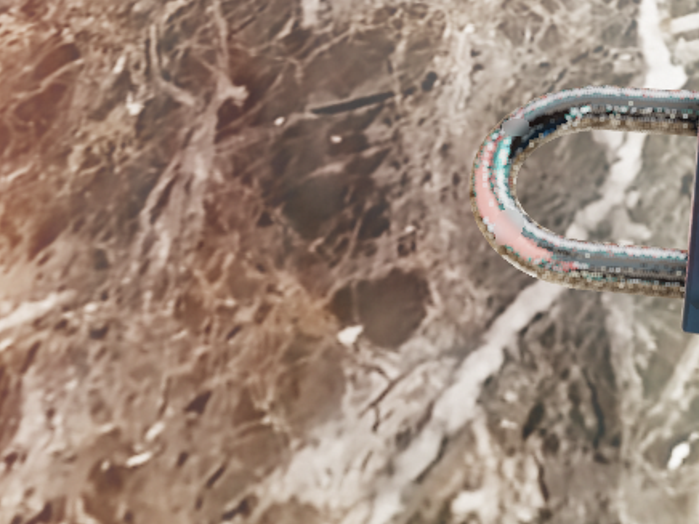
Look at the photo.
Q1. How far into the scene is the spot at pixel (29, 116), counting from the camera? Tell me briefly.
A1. The range from the camera to the spot at pixel (29, 116) is 10in.

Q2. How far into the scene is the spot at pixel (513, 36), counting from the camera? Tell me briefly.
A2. The range from the camera to the spot at pixel (513, 36) is 10in.

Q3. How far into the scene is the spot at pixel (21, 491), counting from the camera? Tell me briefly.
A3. The range from the camera to the spot at pixel (21, 491) is 8in.

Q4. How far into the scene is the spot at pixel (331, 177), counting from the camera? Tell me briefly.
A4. The range from the camera to the spot at pixel (331, 177) is 9in.

